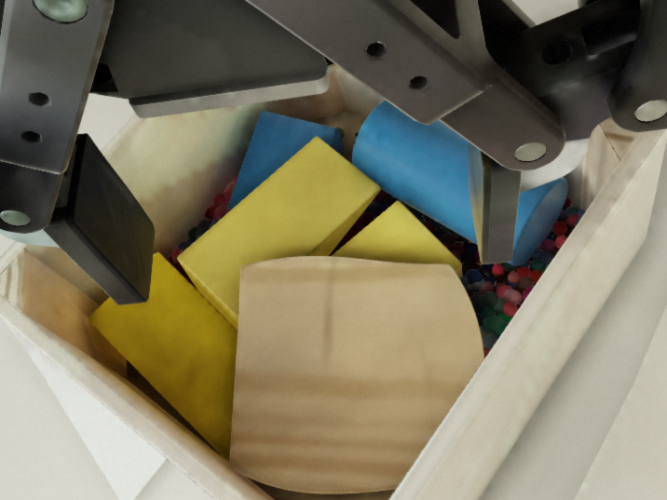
The point at (47, 480) sits 24.5 cm from the camera.
The camera depth at the point at (266, 155) is 25.1 cm.
In terms of distance to the camera, between the point at (138, 215) and the point at (156, 122) the larger belongs to the point at (156, 122).
From the lens, the point at (310, 347) is about 20.8 cm away.
